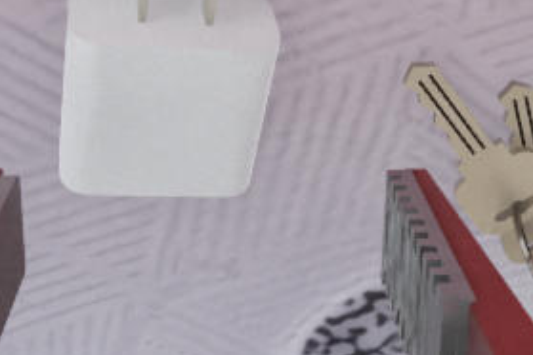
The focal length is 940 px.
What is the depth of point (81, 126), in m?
0.178
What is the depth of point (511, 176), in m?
0.222
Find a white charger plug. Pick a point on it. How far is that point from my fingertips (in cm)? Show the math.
Where the fingertips would meet: pixel (203, 223), depth ≈ 15.7 cm
White charger plug: pixel (180, 104), depth ≈ 17.6 cm
Forward = object depth − fingertip depth = 17.6 − 15.7 = 1.9 cm
Right of the fingertips ≈ -0.5 cm
Down from the fingertips ≈ -1.9 cm
Straight-line distance = √(forward² + right² + down²) = √(1.9² + (-0.5)² + (-1.9)²) = 2.7 cm
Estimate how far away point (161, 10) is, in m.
0.178
